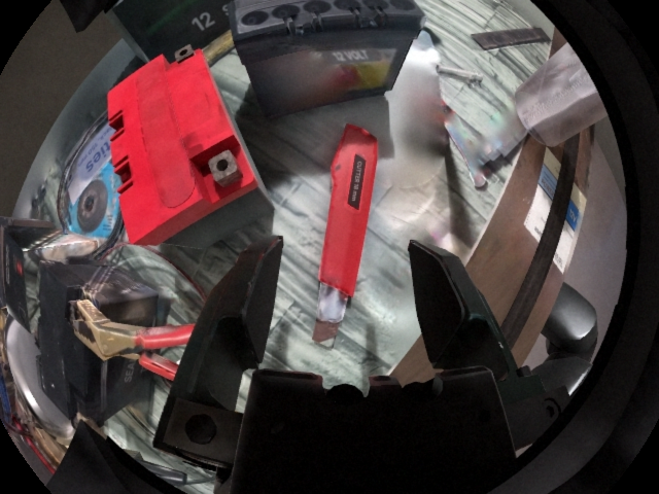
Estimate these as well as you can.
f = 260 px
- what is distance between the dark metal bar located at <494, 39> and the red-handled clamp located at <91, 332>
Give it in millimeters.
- 482 mm
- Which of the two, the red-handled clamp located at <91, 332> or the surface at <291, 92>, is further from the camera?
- The surface at <291, 92> sits farther back.
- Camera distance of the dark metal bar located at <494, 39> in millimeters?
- Looks like 210 mm.
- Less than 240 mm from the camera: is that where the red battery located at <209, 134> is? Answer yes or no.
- Yes.
